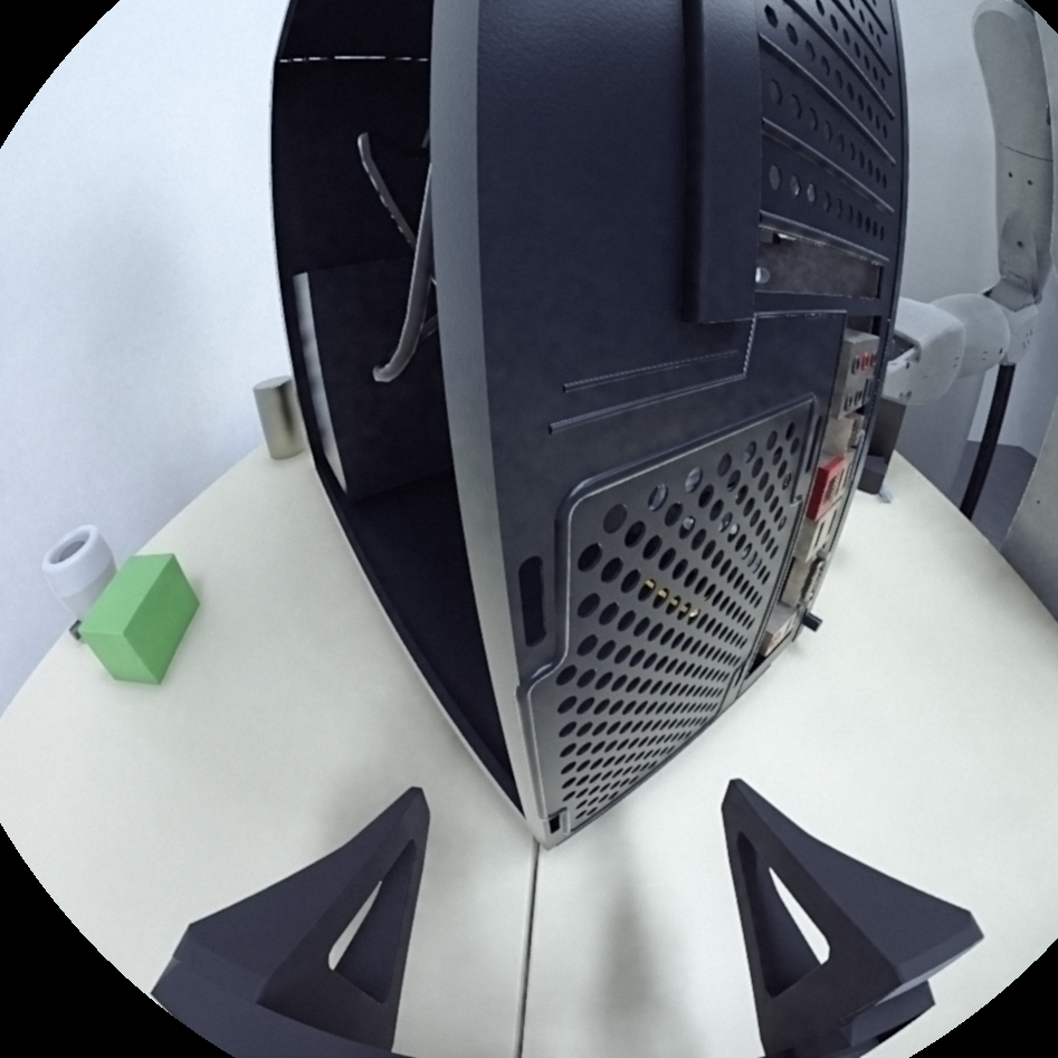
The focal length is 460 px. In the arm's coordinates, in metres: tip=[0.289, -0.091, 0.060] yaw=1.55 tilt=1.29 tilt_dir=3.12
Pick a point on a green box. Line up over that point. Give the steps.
Green box: pixel (132, 647)
Where the gripper would land: (574, 864)
Offset right in the image ≈ -0.257 m
Offset up in the image ≈ 0.052 m
Image right, in the arm's axes = (cos(yaw), sin(yaw)) = (cos(1.55), sin(1.55)) = (0.021, 1.000)
Image up, in the arm's axes = (-sin(yaw), cos(yaw)) = (-1.000, 0.021)
Move = offset right · image right + offset up · image up = -0.257 · (0.021, 1.000) + 0.052 · (-1.000, 0.021) = (-0.057, -0.256) m
New position = tip + move = (0.289, -0.091) + (-0.057, -0.256) = (0.232, -0.347) m
Distance to move = √((-0.057)² + (-0.256)²) = 0.262 m
Already lined up (within 0.02 m)? 0.262 ≥ 0.02, so no
